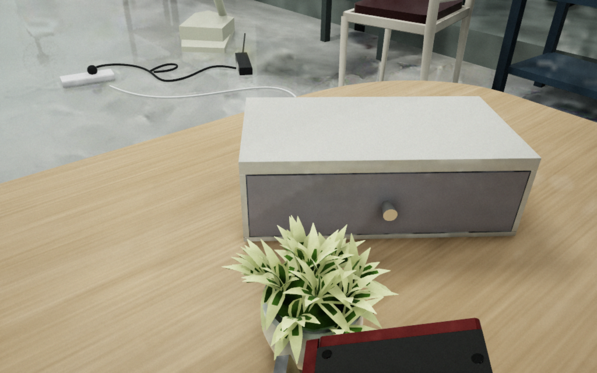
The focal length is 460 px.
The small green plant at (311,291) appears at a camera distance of 0.279 metres.
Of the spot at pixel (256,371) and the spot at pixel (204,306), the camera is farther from the spot at pixel (204,306).
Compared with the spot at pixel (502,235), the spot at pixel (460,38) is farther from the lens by 1.333 metres.
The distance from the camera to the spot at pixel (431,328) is 0.188 metres.
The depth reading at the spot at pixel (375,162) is 0.372 metres.
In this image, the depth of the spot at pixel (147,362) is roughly 0.304 metres.
